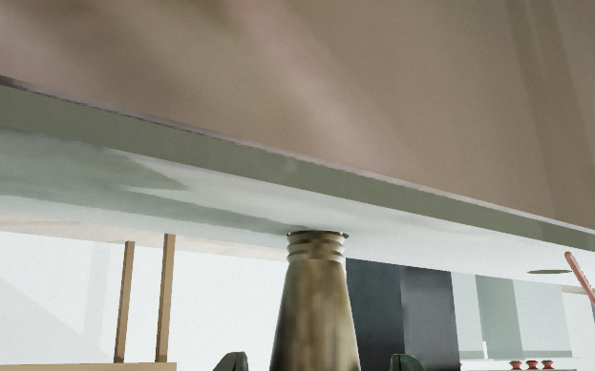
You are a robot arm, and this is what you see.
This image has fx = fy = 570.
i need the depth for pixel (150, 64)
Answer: 6.1 centimetres
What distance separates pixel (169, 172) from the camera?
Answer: 6.6 centimetres
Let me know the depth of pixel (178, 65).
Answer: 6.3 centimetres
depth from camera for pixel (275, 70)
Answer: 7.2 centimetres
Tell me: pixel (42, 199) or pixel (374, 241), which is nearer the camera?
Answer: pixel (42, 199)
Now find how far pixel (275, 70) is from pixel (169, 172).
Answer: 1.9 centimetres
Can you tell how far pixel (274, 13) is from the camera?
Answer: 7.4 centimetres
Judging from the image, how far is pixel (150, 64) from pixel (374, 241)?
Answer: 6.2 centimetres
